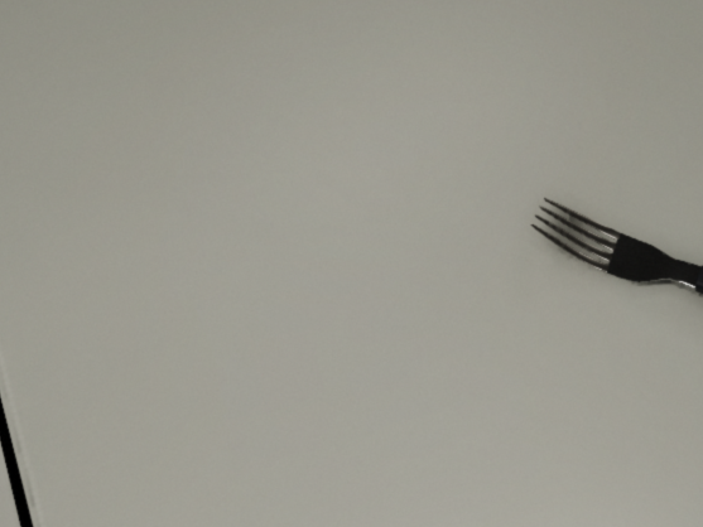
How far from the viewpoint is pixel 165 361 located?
0.598 metres

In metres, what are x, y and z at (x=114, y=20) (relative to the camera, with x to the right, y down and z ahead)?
(-0.153, -0.157, 0.735)

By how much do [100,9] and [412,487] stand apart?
0.399 m

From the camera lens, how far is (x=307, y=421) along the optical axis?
555mm

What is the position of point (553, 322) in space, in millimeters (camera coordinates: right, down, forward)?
(97, 28, 539)

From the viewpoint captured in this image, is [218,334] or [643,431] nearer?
[643,431]

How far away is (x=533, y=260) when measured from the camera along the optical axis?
559 mm

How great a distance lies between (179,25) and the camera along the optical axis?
714mm

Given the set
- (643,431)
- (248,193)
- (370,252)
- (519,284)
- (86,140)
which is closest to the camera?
(643,431)

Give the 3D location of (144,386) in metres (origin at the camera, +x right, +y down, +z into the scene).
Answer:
(-0.108, 0.064, 0.594)

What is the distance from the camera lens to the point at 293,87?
661 millimetres

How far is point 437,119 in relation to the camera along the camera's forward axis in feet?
2.027

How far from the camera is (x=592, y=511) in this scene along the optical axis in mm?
491

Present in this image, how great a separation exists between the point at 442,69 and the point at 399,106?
3.2 cm

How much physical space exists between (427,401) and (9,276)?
269 mm

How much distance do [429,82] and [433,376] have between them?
17.8 centimetres

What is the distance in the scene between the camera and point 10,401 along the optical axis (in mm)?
616

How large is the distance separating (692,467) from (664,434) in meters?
0.019

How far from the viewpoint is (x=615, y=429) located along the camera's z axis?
0.505 metres

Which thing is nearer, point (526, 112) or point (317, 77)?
point (526, 112)

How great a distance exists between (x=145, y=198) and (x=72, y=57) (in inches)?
5.32

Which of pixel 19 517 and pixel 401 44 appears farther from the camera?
pixel 401 44

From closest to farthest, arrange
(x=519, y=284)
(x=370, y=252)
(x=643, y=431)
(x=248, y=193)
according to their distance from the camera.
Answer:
(x=643, y=431) → (x=519, y=284) → (x=370, y=252) → (x=248, y=193)
